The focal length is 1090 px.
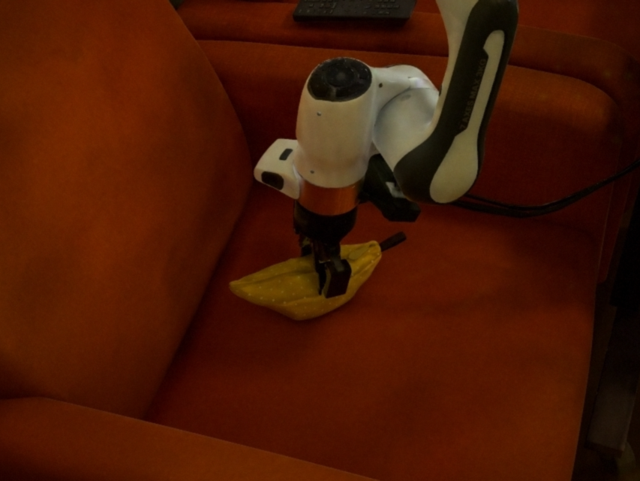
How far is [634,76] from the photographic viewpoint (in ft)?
4.78

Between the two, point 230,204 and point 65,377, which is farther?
point 230,204

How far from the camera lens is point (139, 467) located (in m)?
1.09

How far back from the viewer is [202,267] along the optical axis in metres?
1.45

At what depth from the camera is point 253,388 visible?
4.510 feet

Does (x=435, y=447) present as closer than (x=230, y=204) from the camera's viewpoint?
Yes

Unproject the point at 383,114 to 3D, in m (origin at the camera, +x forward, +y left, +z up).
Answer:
(1.234, -0.072, 0.142)

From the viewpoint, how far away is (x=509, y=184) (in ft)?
4.97

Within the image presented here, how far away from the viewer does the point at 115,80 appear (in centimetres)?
131.4

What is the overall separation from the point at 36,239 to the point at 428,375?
512mm

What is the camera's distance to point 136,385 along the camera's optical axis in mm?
1321

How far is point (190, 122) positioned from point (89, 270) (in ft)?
0.92

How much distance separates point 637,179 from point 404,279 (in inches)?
16.97

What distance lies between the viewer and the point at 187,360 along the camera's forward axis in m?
1.43

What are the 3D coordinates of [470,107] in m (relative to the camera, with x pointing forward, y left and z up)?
(1.149, -0.158, 0.140)

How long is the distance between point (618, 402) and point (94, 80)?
3.344 ft

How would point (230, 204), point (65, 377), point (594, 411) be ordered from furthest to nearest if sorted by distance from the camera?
point (594, 411) → point (230, 204) → point (65, 377)

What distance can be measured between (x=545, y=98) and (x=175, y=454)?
660 mm

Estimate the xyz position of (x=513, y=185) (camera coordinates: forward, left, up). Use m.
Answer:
(1.513, -0.268, 0.076)

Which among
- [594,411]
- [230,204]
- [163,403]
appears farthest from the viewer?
[594,411]

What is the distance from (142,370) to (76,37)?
0.41 metres

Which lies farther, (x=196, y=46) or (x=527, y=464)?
(x=196, y=46)

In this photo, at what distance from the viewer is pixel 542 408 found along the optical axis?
1339mm
